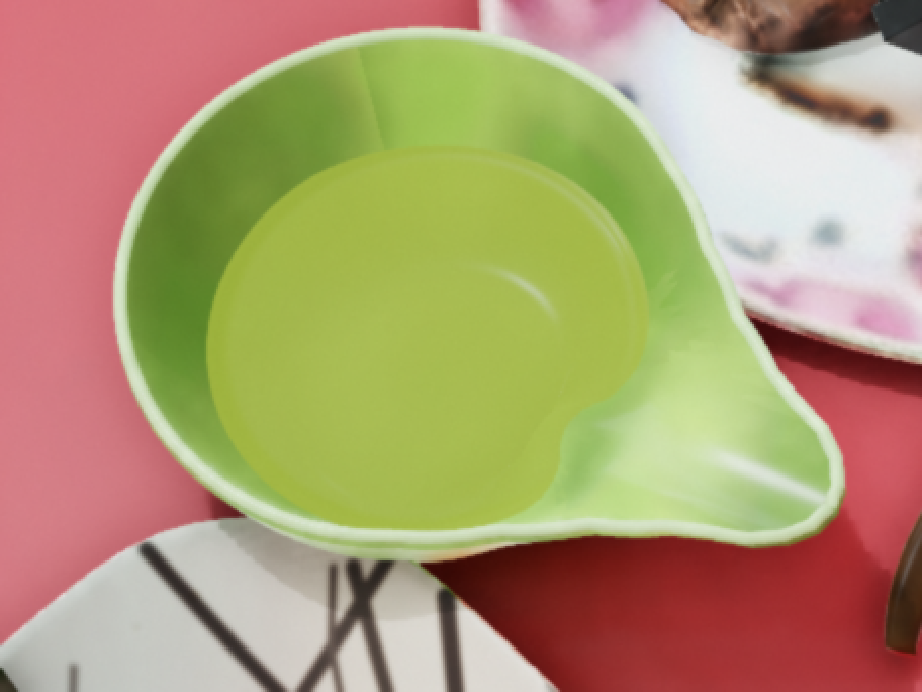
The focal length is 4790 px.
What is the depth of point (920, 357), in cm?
76.9
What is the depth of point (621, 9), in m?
0.805
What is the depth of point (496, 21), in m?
0.793
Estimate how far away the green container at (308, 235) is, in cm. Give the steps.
Real size: about 9.5 cm
Edge pixels: (113, 308), (733, 281)
Size in pixels = sqrt((733 - 113)^2 + (308 - 281)^2) = 621 px
Depth = focal length * real size / size in pixels = 4790 * 9.5 / 621 = 73.3 cm
